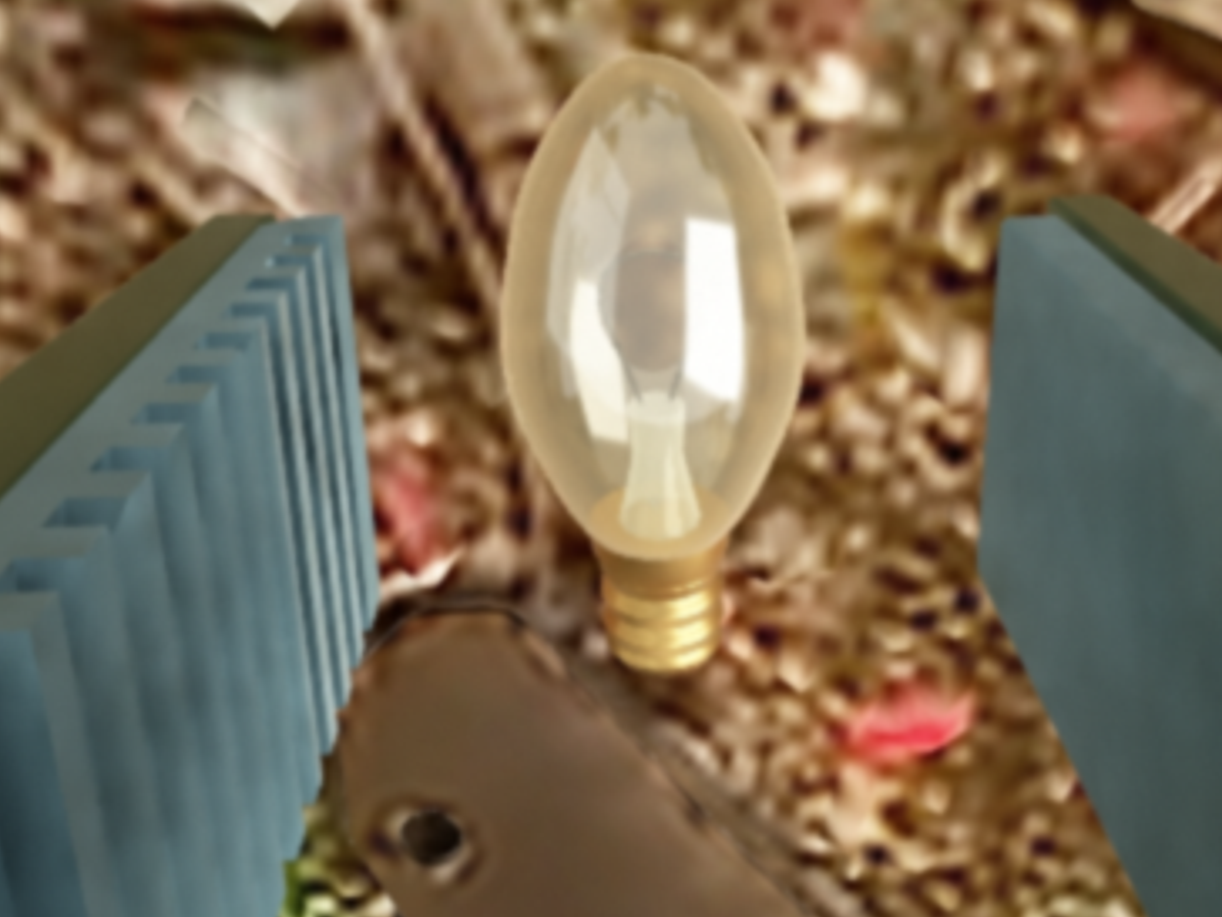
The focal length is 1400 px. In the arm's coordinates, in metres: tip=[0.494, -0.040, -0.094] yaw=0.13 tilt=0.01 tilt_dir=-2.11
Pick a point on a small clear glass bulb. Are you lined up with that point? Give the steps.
Small clear glass bulb: pixel (632, 314)
Spot straight below the gripper: (666, 378)
Gap right in the image ≈ -0.002 m
Gap up in the image ≈ 0.004 m
Image right, in the arm's axes = (cos(yaw), sin(yaw)) = (cos(0.13), sin(0.13)) = (0.992, 0.130)
Image up, in the arm's axes = (-sin(yaw), cos(yaw)) = (-0.130, 0.992)
Move = gap right × image right + gap up × image up = -0.002 × (0.992, 0.130) + 0.004 × (-0.130, 0.992) = (-0.003, 0.004) m
Goal = tip + move = (0.494, -0.040) + (-0.003, 0.004) = (0.491, -0.036) m
Distance to move = √((-0.003)² + 0.004²) = 0.005 m
Lined up (within 0.02 m)? 0.005 < 0.02, so yes
